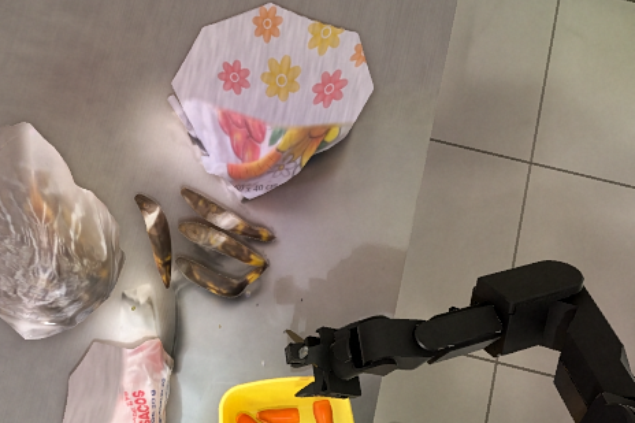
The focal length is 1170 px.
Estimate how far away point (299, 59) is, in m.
2.038
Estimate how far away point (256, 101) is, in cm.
200.7
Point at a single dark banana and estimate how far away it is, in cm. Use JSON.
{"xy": [162, 240], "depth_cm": 193.2}
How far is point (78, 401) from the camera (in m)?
1.863
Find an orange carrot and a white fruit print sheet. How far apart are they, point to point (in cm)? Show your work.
Orange carrot: at (283, 418), depth ~ 186.1 cm
White fruit print sheet: at (251, 91), depth ~ 201.5 cm
Offset across the image ~ 53.9 cm
Depth offset = 201.5 - 186.1 = 15.4 cm
Distance = sqrt(offset across the image**2 + depth offset**2) = sqrt(53.9**2 + 15.4**2) = 56.1 cm
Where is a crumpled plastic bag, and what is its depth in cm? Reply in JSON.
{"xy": [71, 267], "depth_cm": 188.6}
